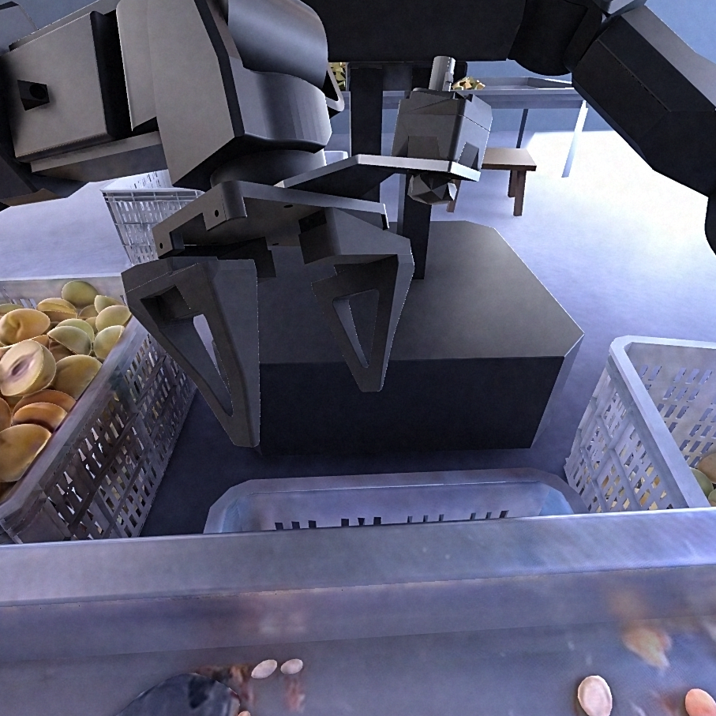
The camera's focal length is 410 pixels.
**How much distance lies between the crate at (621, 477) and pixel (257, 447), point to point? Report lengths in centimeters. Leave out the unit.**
55.7

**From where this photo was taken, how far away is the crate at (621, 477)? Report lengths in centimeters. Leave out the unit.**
54.2

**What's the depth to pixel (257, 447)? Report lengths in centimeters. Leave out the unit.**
72.5

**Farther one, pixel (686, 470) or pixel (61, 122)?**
pixel (686, 470)

